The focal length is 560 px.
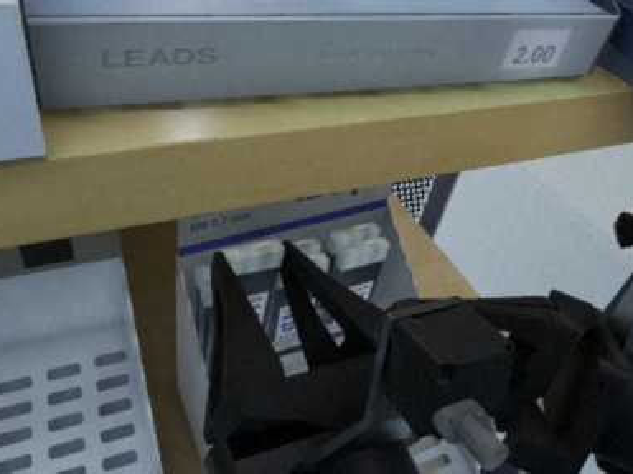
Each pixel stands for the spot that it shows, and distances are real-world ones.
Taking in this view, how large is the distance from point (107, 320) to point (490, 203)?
3.182 ft

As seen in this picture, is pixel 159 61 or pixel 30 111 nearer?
pixel 30 111

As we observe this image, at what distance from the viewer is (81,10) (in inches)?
4.59

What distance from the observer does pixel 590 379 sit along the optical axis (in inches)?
9.78

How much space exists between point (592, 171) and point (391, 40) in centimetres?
132.8

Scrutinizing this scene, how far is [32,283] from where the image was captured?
285mm

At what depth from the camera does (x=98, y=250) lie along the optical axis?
289 mm

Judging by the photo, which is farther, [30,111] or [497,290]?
[497,290]

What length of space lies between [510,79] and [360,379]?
114 millimetres

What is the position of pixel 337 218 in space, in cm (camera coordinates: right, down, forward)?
(1.2, -1.1, 32.7)

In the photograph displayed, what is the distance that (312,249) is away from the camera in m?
0.32

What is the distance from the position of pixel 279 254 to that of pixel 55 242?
4.50 inches

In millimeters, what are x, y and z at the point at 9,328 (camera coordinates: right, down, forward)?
(-170, 51, 299)

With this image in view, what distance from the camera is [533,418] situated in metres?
0.28

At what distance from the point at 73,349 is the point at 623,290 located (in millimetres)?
334

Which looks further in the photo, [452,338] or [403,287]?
[403,287]

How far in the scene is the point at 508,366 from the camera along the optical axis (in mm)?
142

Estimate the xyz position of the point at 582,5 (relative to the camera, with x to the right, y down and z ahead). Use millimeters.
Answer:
(80, -70, 175)

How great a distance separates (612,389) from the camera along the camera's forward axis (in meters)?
0.25

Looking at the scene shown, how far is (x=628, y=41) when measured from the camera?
185 millimetres

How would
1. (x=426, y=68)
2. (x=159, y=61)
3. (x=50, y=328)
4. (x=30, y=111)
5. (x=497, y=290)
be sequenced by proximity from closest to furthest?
(x=30, y=111) → (x=159, y=61) → (x=426, y=68) → (x=50, y=328) → (x=497, y=290)

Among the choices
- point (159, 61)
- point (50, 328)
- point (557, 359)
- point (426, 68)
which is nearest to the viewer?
point (159, 61)

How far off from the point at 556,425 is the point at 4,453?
0.28 meters
